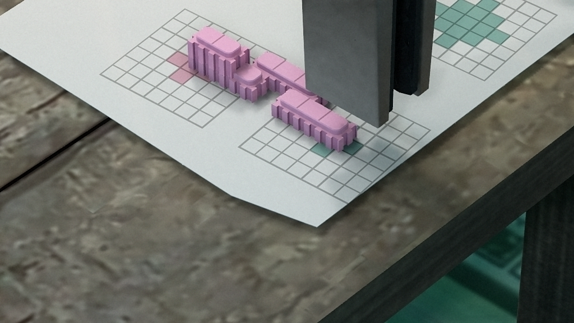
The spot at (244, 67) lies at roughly 585mm from the camera.
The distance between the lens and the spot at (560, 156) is 581mm.
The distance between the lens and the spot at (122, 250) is 547mm.
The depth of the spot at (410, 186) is 562mm.
